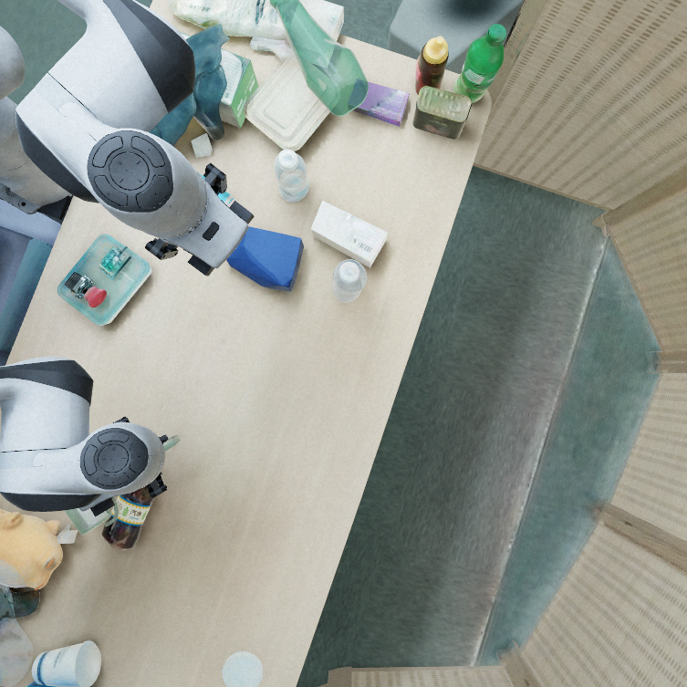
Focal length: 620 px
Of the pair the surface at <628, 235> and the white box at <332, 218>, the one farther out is the surface at <628, 235>.
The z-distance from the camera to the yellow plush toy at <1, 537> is 106cm.
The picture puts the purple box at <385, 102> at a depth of 116cm.
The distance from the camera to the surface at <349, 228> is 111cm.
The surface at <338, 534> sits 113cm from the camera.
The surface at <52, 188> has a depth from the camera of 114cm.
